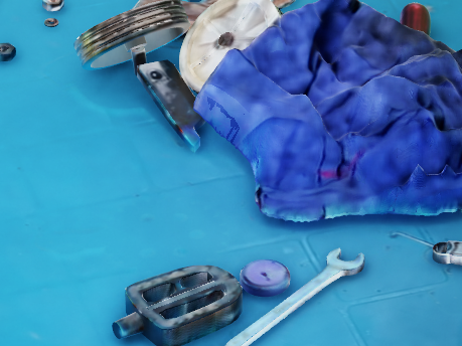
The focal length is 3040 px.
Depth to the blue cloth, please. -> That's 2.43 meters.
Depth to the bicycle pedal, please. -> That's 2.31 meters.
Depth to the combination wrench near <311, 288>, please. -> That's 2.34 meters.
